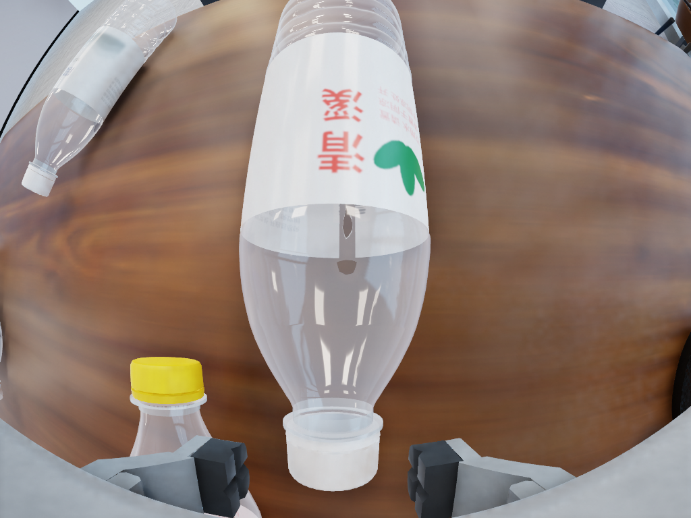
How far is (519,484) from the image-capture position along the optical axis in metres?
0.038

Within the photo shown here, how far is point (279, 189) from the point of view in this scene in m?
0.075

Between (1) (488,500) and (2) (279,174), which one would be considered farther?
(2) (279,174)

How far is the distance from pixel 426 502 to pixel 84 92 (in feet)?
1.012

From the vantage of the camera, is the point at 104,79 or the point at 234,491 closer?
the point at 234,491

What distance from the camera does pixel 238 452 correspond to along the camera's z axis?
0.214 feet

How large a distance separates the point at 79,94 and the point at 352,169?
246 mm

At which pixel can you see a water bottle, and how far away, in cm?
(82,114), 15.3 cm

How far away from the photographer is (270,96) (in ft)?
0.289

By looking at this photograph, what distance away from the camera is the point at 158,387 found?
85mm

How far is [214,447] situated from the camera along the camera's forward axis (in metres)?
0.062

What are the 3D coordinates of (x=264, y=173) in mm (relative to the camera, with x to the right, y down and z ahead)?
(-23, -24, 80)

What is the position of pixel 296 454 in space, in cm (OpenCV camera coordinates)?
(-1.5, 6.0, 7.7)

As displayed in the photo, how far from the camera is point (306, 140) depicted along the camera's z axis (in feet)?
0.248

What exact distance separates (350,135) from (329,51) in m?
0.037

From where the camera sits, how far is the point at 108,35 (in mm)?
142

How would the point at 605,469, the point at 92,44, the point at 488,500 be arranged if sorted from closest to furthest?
the point at 605,469, the point at 488,500, the point at 92,44
